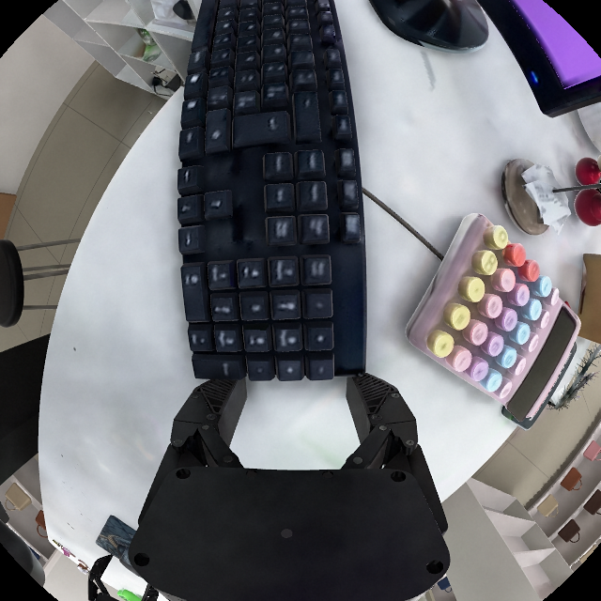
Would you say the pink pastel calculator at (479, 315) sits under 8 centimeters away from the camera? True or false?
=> false
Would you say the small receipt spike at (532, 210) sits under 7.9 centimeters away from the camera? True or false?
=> false
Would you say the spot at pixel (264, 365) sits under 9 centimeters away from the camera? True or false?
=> false
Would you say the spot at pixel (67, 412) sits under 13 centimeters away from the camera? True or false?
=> false
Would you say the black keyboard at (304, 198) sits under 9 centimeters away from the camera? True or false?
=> false
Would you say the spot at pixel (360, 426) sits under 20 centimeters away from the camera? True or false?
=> true
